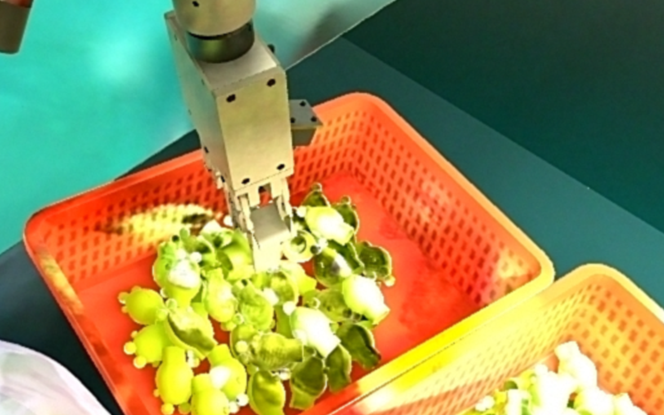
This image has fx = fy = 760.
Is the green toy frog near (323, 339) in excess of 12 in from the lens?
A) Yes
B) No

A

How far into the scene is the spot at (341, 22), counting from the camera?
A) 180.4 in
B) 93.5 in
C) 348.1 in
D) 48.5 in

B

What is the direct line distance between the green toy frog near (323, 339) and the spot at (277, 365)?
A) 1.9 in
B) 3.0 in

A

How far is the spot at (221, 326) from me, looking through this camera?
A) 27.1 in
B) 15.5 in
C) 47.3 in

A

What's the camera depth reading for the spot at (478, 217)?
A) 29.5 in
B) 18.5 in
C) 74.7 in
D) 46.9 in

A

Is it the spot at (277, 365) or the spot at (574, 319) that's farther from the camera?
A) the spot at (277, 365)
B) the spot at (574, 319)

B

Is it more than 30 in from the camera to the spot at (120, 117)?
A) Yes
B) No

A

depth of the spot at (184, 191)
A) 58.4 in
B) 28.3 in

B

